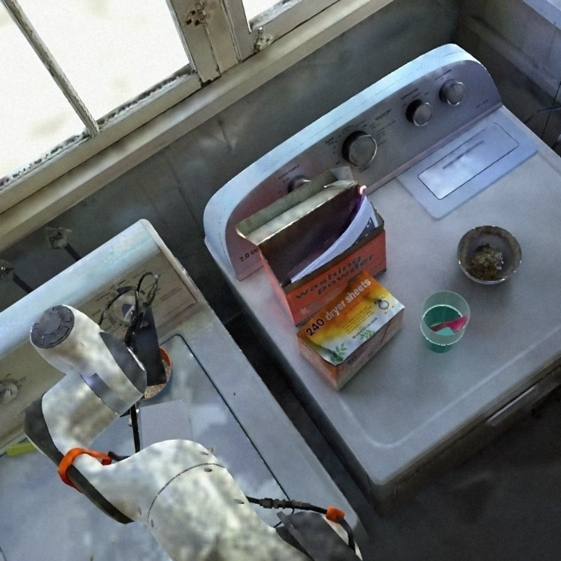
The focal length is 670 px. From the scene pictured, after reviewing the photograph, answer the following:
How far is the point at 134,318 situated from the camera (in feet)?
3.54

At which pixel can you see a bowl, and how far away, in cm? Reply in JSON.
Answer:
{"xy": [508, 246], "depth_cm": 135.1}

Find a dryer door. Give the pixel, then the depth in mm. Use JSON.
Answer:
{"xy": [411, 483], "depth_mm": 1536}

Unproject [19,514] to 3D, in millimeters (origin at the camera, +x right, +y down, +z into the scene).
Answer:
(-510, 457, 1307)

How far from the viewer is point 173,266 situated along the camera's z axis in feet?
4.34

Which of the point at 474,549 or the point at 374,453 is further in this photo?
the point at 474,549

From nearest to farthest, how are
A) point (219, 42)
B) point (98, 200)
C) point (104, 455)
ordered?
point (104, 455)
point (219, 42)
point (98, 200)

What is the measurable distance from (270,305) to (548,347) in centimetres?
55.5

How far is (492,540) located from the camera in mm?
1989

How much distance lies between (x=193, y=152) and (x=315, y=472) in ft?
2.53

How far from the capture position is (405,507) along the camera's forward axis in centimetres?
206.3

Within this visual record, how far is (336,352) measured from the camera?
120.0cm

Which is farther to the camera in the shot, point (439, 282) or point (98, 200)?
point (98, 200)

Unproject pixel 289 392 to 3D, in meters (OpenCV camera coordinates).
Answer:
(0.031, 0.379, 2.262)

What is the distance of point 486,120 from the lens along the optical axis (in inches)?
59.43

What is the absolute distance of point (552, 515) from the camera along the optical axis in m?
1.99

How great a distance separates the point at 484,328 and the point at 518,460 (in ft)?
3.08

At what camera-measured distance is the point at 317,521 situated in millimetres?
752

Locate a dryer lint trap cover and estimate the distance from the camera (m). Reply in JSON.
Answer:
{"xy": [459, 165], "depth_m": 1.473}

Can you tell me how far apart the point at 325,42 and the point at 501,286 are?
0.66m
